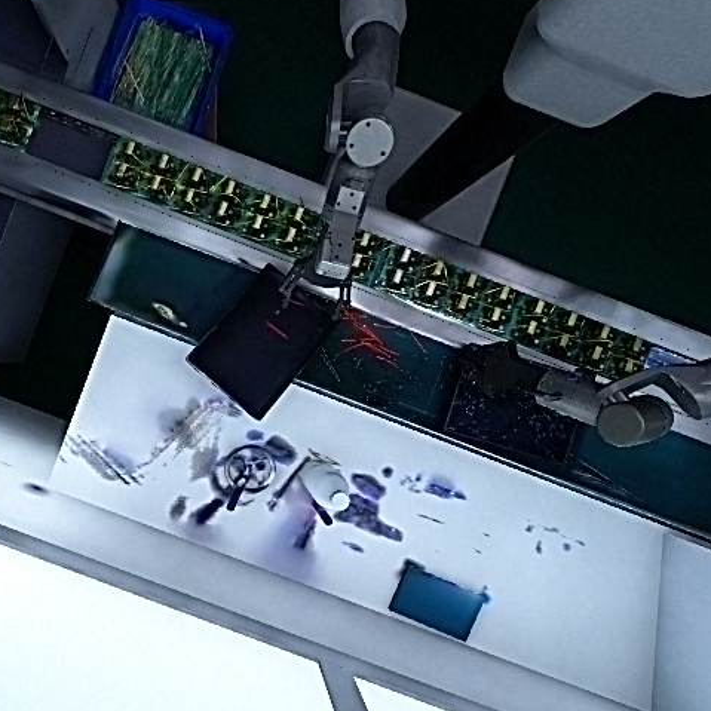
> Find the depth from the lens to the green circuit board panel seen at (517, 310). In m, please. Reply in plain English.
It's 1.167 m away.
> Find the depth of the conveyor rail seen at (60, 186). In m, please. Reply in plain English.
It's 0.940 m away.
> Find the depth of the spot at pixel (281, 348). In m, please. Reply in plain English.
It's 1.006 m away.
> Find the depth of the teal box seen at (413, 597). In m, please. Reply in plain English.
It's 1.162 m away.
